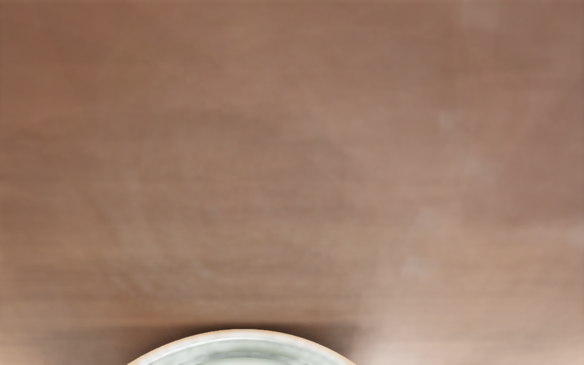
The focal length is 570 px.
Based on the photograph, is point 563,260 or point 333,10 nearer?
point 333,10

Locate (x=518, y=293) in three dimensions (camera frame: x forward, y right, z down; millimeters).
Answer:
(80, 32, 16)

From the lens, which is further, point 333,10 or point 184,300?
point 184,300

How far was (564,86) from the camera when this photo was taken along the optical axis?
0.170 feet

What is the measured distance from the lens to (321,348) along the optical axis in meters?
0.082

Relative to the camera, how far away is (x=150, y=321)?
0.272 ft

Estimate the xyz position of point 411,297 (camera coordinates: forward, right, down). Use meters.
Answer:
(0.080, 0.017, 0.016)

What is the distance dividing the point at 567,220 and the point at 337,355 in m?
0.036

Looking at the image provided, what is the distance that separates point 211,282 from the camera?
75 millimetres

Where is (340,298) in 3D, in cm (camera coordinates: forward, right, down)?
(7.9, 0.7, 1.6)

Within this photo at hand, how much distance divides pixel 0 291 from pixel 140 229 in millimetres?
25

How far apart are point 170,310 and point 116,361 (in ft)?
0.066

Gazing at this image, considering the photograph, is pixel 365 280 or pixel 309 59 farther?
pixel 365 280

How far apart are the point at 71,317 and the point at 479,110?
0.062 m

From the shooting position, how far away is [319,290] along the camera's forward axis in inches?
3.05

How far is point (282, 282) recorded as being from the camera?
7.6cm

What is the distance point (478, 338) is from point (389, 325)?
0.051 ft

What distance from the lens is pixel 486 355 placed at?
0.094 metres

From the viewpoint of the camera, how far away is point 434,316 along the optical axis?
84mm

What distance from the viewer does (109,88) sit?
5.1 cm
